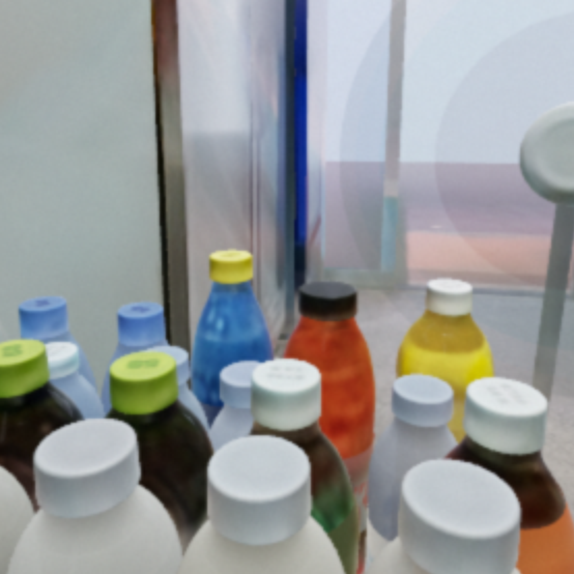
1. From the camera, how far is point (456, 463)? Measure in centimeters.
I'd say 17.1 centimetres.
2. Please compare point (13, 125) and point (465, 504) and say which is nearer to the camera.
Point (465, 504), I think.
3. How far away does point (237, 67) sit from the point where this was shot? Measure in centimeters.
Close to 117.8 centimetres.
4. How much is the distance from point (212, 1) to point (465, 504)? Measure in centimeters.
Close to 104.4 centimetres.
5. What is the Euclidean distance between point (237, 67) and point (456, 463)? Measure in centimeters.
I get 116.6 centimetres.
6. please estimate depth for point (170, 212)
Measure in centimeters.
Approximately 91.5 centimetres.
